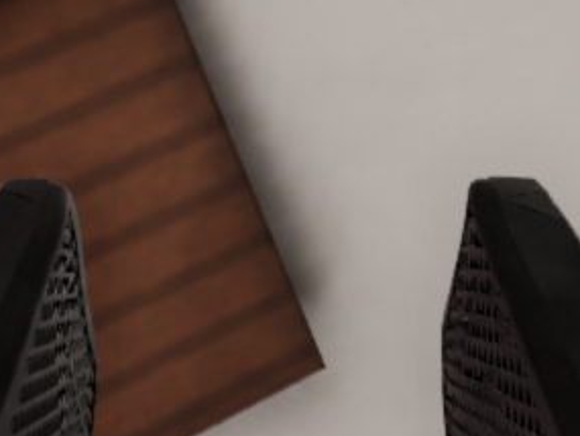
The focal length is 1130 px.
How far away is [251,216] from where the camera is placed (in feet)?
0.406

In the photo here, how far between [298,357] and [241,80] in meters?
0.032

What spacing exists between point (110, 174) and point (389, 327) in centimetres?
4.2

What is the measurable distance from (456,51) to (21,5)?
0.052 meters

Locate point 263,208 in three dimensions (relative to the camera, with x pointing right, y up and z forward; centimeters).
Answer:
(-0.3, 0.1, 13.2)

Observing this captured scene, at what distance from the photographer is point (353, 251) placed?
136 mm

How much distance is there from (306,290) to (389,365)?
0.015 m

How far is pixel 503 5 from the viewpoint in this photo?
13.5cm

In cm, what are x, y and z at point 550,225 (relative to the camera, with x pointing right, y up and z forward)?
(1.9, -0.1, 8.4)

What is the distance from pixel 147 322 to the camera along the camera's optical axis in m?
0.122

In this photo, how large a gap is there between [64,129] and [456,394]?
4.9 centimetres

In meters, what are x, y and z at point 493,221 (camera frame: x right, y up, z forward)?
(0.015, 0.000, 0.084)

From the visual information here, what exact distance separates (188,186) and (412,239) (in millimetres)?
31

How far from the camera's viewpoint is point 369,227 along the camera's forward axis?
13.6 cm

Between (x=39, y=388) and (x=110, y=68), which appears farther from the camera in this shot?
(x=110, y=68)

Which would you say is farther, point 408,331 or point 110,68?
point 408,331

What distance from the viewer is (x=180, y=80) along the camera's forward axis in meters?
0.119

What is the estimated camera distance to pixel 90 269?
11.9 cm

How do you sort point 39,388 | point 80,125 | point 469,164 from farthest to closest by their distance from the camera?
point 469,164 → point 80,125 → point 39,388

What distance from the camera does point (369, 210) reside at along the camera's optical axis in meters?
0.136

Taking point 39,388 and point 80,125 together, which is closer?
point 39,388

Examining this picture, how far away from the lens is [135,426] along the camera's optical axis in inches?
4.84

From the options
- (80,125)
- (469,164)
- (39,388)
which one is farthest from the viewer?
(469,164)
